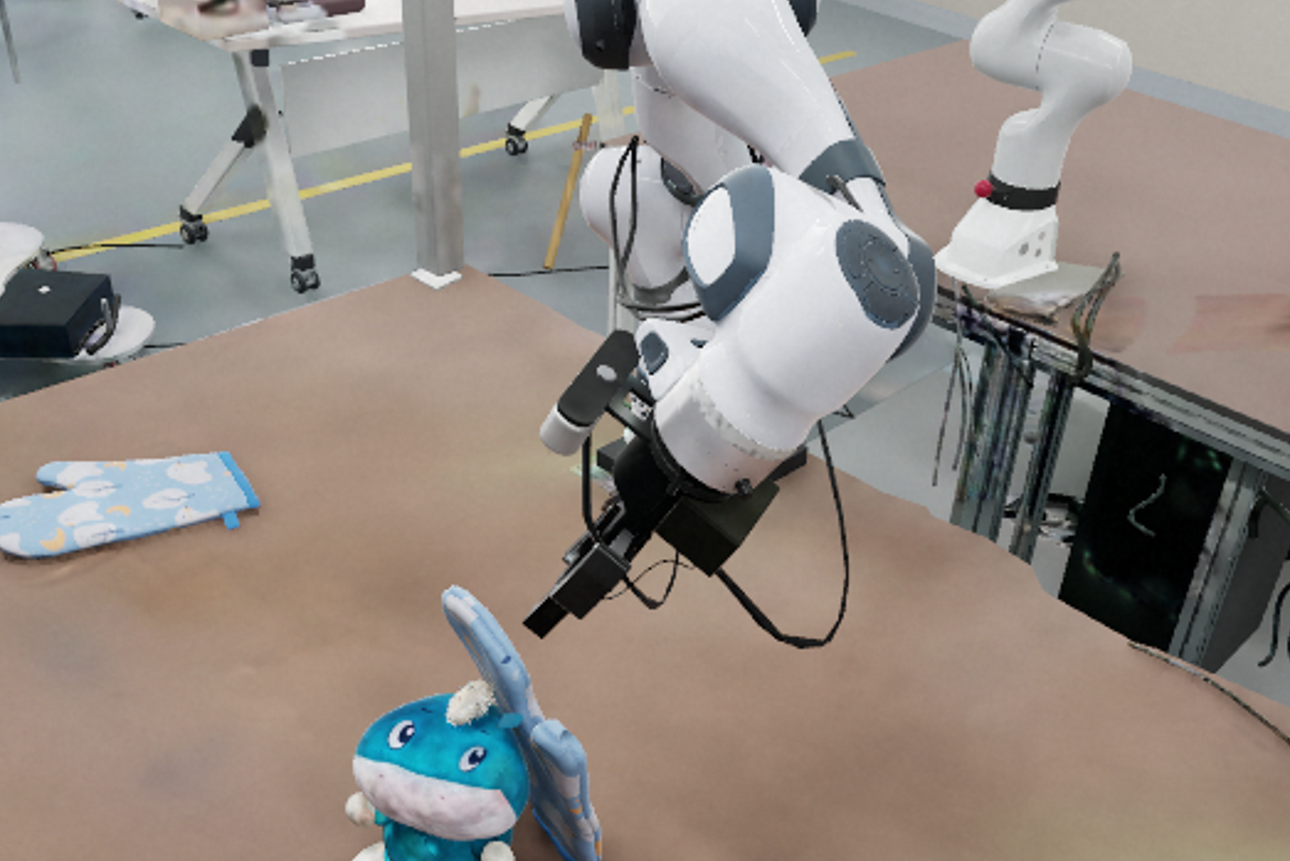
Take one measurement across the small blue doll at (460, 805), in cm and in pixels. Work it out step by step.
True span ≈ 12.3 cm
Endpoints: (360, 788), (518, 816)
Apparent span = √((518 - 360)² + (816 - 788)²) = 160 px
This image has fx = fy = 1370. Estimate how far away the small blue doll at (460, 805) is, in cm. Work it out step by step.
Depth = focal length · true span / apparent span = 1370 · 12.3 / 160 = 105.3 cm
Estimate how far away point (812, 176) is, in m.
0.999
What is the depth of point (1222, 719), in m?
1.407
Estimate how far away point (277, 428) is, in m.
1.698
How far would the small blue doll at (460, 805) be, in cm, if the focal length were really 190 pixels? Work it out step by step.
Depth = focal length · true span / apparent span = 190 · 12.3 / 160 = 14.6 cm
